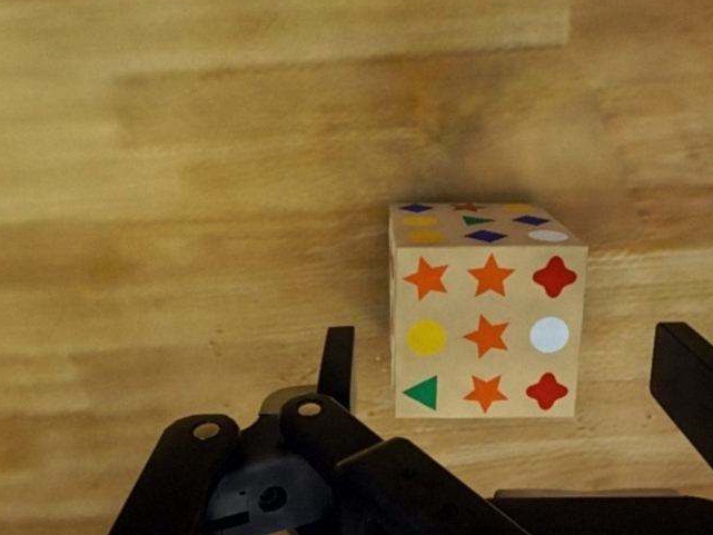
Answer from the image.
Relative to the camera, the point at column 654, row 241 sits at a depth of 224 millimetres.
Along the camera's viewing axis, the multicolour puzzle cube at pixel column 485, row 347 is 178 millimetres out.
The vector from the multicolour puzzle cube at pixel column 485, row 347 to the point at column 602, row 149 has a length of 93 millimetres.
Relative to the camera, the point at column 696, row 343 sits at a depth of 140 millimetres.
The point at column 452, row 405 lies at roughly 185 millimetres from the camera.
The point at column 174, row 238 lies at a distance from the point at column 557, row 127 of about 153 millimetres.
The point at column 602, row 149 is at a depth of 213 millimetres.
